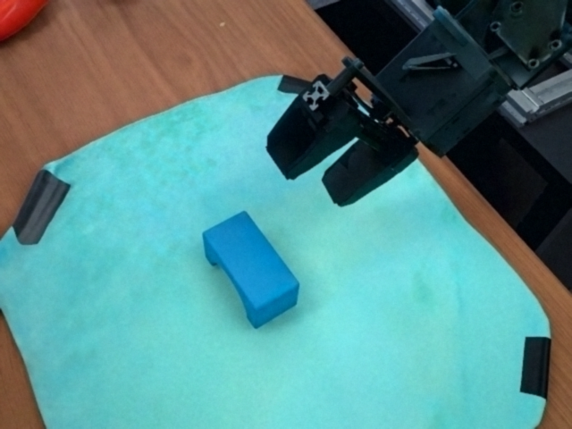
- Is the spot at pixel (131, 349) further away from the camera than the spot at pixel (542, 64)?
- yes
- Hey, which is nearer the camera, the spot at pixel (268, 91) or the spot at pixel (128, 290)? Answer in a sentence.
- It looks like the spot at pixel (128, 290) is nearer.
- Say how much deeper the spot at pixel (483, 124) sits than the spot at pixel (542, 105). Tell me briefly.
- By about 54.4 cm.
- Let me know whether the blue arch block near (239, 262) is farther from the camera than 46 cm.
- no
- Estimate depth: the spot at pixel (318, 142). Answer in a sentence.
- Its depth is about 28.1 cm.
